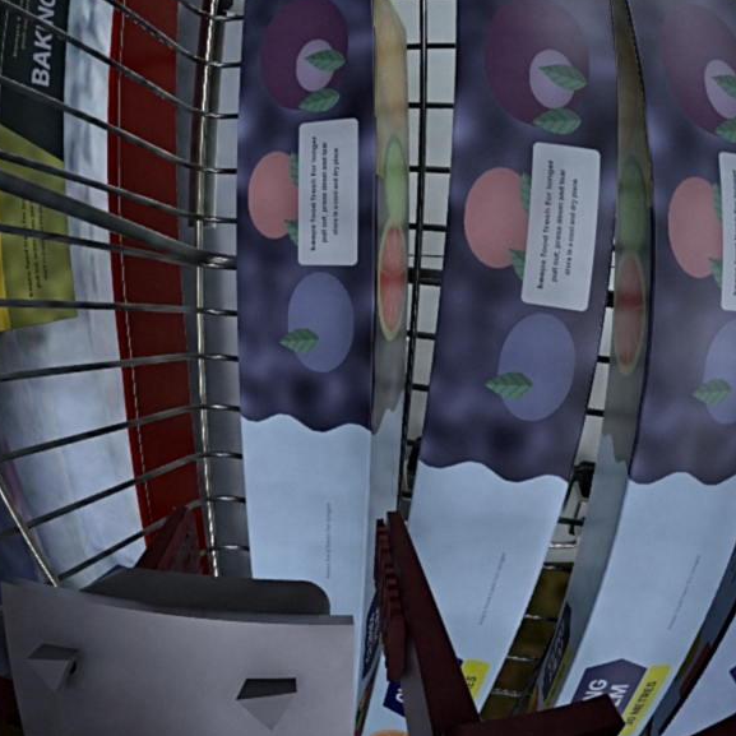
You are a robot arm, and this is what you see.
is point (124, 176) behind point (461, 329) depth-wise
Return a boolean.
true
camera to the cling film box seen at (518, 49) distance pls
roughly 0.096 m
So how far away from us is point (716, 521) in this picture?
roughly 0.106 m
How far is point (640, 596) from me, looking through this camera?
roughly 0.117 m
